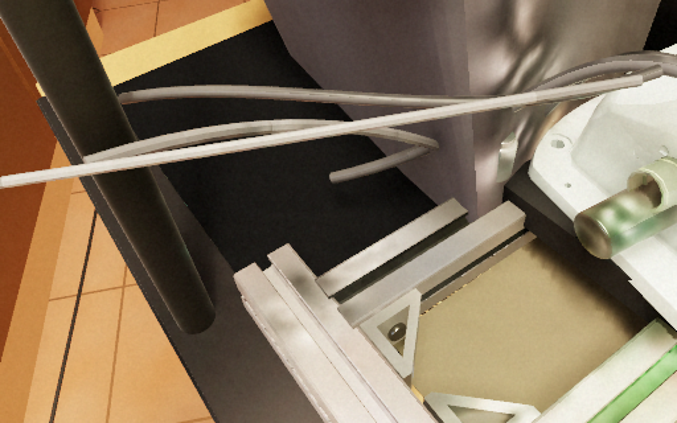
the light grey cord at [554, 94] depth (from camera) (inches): 7.6
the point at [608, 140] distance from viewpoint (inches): 11.8
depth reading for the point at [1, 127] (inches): 47.5
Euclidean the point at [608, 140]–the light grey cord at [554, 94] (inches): 5.0
